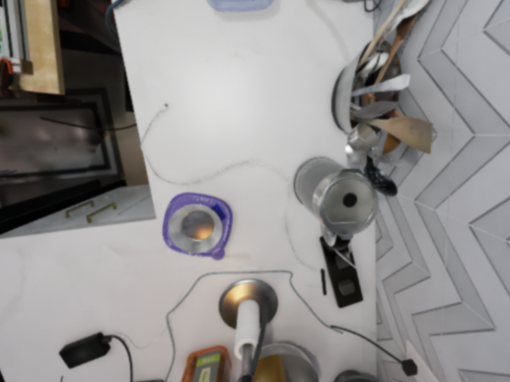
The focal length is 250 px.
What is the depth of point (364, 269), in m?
0.807
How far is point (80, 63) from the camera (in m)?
1.370
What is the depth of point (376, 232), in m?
0.777
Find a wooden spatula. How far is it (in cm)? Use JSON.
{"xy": [421, 135], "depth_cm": 40.8}
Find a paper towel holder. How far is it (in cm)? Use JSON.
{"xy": [240, 309], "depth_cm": 72.6}
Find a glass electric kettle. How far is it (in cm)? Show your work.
Pixel: (349, 209)
Opposite edges: (311, 213), (367, 179)
Span in pixels = √((367 − 311)² + (213 − 179)²) = 66 px
Physical span ≈ 14.2 cm
Depth = focal length × physical span ÷ span in pixels = 250 × 14.2 ÷ 66 = 53.8 cm
